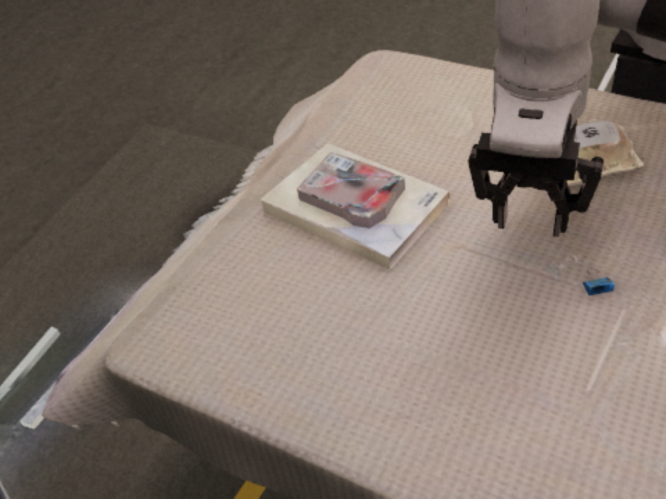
What's the camera depth reading for the cream book at (391, 236)? Measure in cm. ~93.9 cm.
How far from the camera would you say the small rectangular package at (350, 186) is? Measure in cm. ~97.3 cm.
Distance of the spot at pixel (630, 83) from the lens? Measure in cm. ~120.5 cm.
